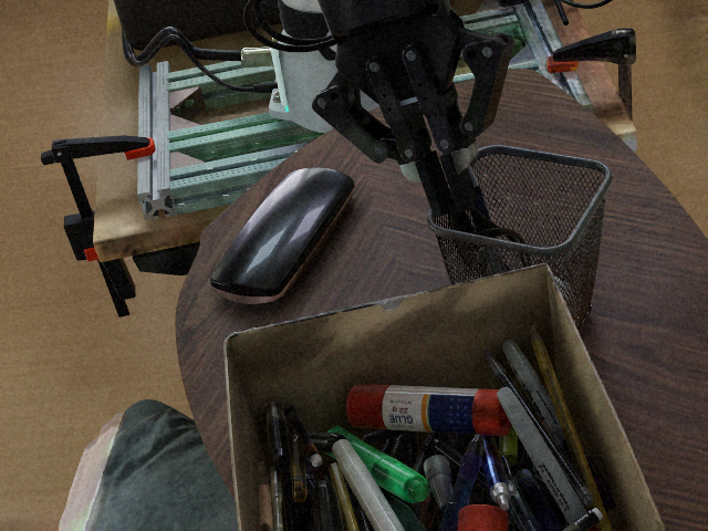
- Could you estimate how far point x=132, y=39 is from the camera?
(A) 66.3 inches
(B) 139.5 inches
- A
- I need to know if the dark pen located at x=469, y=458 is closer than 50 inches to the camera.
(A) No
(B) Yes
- B
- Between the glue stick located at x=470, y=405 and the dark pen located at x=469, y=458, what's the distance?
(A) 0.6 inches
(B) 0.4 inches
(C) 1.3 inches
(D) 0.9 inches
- C
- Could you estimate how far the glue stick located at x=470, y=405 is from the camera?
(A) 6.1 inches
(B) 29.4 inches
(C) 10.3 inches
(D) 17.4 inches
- B
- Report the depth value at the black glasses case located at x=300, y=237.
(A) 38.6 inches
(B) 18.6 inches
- A
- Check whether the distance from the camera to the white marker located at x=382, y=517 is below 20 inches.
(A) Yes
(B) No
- B
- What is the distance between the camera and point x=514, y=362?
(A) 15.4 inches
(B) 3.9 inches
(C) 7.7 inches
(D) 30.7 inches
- D
